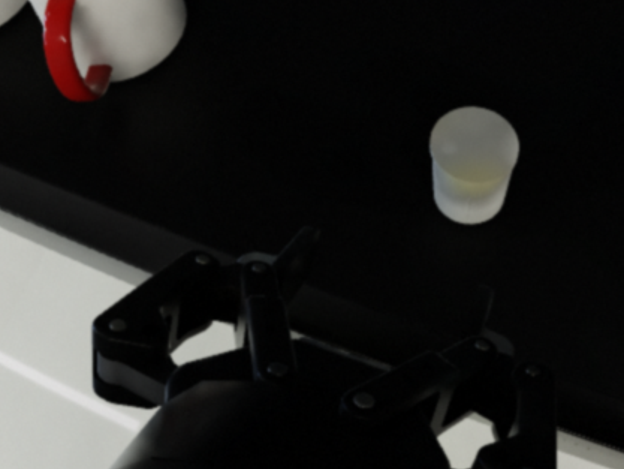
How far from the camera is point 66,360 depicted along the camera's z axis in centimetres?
107.5

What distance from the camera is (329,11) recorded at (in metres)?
0.455

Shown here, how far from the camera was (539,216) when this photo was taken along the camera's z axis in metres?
0.389

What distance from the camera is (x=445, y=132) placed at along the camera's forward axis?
359mm

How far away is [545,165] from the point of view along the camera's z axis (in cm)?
40.0

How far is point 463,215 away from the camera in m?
0.382

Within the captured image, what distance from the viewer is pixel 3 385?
42.08 inches

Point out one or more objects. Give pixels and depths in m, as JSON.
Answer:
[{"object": "white mug", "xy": [115, 29], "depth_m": 0.407}]

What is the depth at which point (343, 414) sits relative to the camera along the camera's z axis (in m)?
0.210
